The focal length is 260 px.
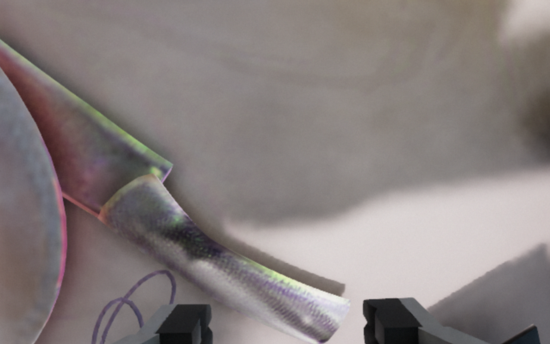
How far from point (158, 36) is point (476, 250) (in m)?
0.195

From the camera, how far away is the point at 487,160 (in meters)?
0.136

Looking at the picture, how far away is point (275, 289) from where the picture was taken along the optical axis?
119 mm

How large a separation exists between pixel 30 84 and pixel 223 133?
64 millimetres

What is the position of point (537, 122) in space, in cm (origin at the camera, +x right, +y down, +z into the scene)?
(13.6, -2.5, 13.5)

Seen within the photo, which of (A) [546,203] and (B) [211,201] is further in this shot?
(A) [546,203]

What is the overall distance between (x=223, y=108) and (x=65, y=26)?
5.7cm

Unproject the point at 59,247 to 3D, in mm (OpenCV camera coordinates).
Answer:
(-75, 26, 91)

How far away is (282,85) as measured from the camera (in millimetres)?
105

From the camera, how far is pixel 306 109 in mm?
110

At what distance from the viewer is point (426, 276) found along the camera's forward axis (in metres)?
0.151

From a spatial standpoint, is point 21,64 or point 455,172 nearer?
point 21,64

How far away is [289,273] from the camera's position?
132mm

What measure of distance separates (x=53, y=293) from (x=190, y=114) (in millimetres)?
83

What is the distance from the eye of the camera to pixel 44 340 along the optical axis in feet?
0.383

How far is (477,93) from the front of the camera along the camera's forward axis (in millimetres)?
123

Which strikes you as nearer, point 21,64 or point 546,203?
point 21,64

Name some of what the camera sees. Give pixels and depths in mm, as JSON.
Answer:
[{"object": "metal kitchen utensil", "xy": [144, 214], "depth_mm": 97}]
